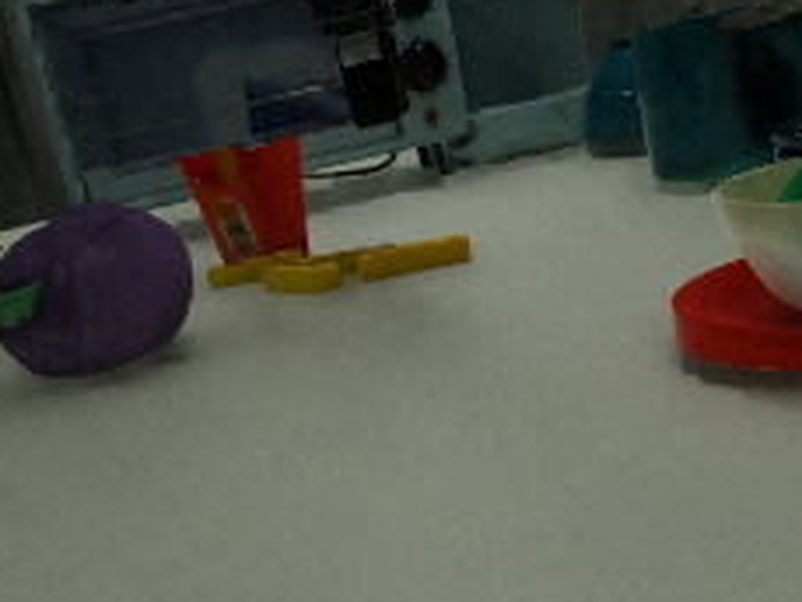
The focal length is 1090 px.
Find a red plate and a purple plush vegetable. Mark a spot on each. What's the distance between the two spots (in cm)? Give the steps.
Red plate: at (712, 327), depth ≈ 27.4 cm
Purple plush vegetable: at (89, 264), depth ≈ 41.4 cm
Gap across the image ≈ 20.4 cm
Depth gap = 41.4 - 27.4 = 14.0 cm
Total distance = sqrt(gap across the image^2 + depth gap^2) = sqrt(20.4^2 + 14.0^2) = 24.7 cm
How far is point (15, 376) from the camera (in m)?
0.475
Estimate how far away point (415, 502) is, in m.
0.243
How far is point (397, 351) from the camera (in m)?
0.374
